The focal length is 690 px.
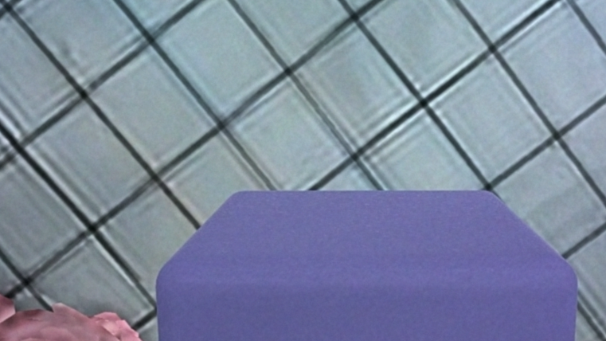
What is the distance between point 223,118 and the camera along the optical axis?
1.016ft

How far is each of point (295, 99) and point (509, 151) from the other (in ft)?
0.32

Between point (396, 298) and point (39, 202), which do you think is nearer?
point (396, 298)

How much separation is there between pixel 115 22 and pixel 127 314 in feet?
0.43

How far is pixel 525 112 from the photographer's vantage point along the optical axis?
0.981ft

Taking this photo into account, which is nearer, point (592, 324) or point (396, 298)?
point (396, 298)

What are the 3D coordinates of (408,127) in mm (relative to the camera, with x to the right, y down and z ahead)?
(47, -19, 304)

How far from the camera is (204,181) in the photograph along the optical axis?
31.5cm

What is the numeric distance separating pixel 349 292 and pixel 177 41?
0.719 ft

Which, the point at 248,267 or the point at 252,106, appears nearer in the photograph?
the point at 248,267

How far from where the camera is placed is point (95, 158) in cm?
31.7

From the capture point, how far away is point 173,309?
11.2 cm

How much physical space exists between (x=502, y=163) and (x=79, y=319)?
7.30 inches

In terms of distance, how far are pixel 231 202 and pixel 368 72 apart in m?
0.16

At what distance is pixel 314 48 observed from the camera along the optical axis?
30.2cm

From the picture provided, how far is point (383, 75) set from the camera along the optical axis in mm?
301

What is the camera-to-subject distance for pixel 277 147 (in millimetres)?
310

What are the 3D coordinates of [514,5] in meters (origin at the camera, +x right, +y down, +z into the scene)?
(0.090, -0.071, 0.293)

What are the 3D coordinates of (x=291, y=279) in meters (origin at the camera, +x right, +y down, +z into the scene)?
(-0.002, 0.017, 0.110)

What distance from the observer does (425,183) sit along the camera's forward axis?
0.31 meters

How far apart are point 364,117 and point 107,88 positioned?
11.3 cm
